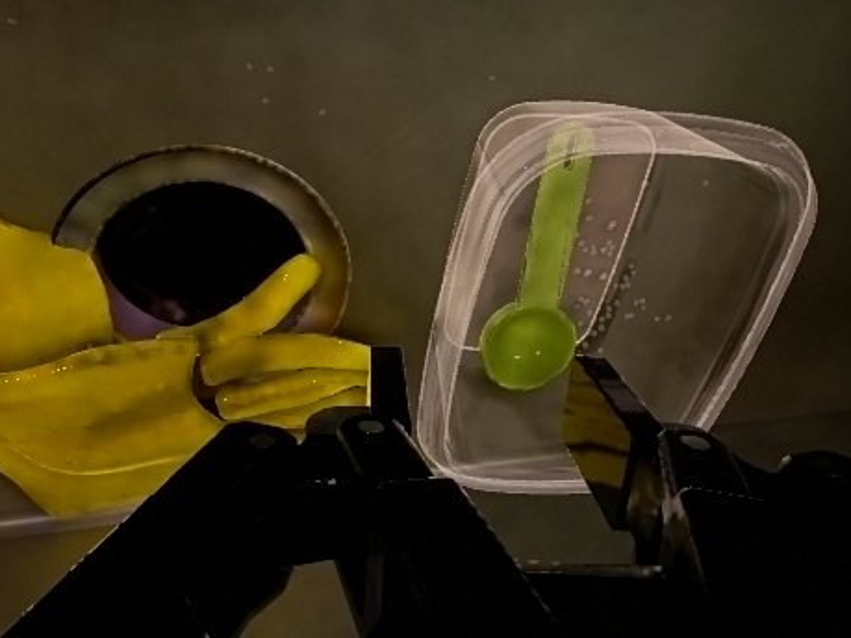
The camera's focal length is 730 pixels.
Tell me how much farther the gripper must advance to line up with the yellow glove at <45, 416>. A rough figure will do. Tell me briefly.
11 cm.
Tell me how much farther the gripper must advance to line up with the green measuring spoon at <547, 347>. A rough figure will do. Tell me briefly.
15 cm.
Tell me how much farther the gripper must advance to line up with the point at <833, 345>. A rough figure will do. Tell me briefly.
18 cm.
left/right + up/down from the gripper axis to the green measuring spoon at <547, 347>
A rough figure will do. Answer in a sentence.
In the gripper's frame, pointing the fingers straight at the green measuring spoon at <547, 347> calls for a shift of 6 cm to the right and 5 cm down.
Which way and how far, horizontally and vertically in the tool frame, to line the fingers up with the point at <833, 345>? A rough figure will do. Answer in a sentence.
Aligning the claw with the point at <833, 345> in the end effector's frame takes 21 cm to the right and 6 cm down.
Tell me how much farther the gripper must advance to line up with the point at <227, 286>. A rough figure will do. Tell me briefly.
19 cm.
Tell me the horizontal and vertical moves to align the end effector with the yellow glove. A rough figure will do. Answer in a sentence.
It needs 16 cm to the left and 7 cm down.
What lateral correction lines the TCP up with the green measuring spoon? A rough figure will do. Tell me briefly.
About 6 cm to the right.
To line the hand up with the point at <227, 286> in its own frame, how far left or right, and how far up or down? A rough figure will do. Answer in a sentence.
To center the point at <227, 286> on the tool axis, the gripper moves 9 cm to the left and 4 cm down.
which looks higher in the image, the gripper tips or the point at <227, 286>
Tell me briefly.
In the image, the point at <227, 286> appears higher than the gripper tips.
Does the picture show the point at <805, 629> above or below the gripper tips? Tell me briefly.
In the picture, the point at <805, 629> is below the gripper tips.
